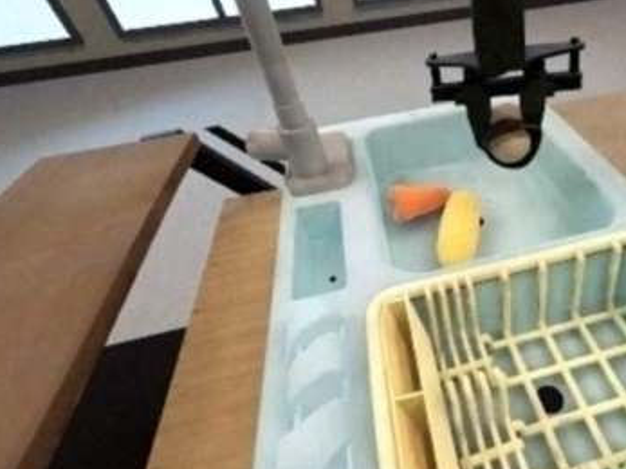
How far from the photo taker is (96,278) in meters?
0.341

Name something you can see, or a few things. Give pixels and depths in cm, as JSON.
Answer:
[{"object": "orange toy carrot", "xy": [412, 206], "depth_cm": 35.0}, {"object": "yellow dish rack", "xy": [390, 356], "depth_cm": 20.6}, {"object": "yellow corn", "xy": [462, 206], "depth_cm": 31.1}]

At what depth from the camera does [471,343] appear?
25.1 cm

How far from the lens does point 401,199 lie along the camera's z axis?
348 mm

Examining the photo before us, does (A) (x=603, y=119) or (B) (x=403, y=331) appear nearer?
(B) (x=403, y=331)

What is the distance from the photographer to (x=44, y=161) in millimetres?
518

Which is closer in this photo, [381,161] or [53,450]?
[53,450]

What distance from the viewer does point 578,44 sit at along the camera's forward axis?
199mm

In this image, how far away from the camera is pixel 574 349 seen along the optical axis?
220 millimetres

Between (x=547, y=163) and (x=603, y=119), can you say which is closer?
(x=547, y=163)

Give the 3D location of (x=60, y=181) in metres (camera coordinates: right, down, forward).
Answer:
(-0.206, -0.052, 0.474)

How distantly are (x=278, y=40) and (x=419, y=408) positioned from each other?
0.242 metres

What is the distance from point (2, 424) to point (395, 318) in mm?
198

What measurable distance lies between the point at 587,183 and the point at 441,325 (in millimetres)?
159

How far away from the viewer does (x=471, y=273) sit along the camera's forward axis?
220 mm

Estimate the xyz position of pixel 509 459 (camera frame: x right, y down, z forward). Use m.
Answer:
(0.107, 0.122, 0.197)

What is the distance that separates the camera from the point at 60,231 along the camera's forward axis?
0.402 m

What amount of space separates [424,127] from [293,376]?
286 millimetres
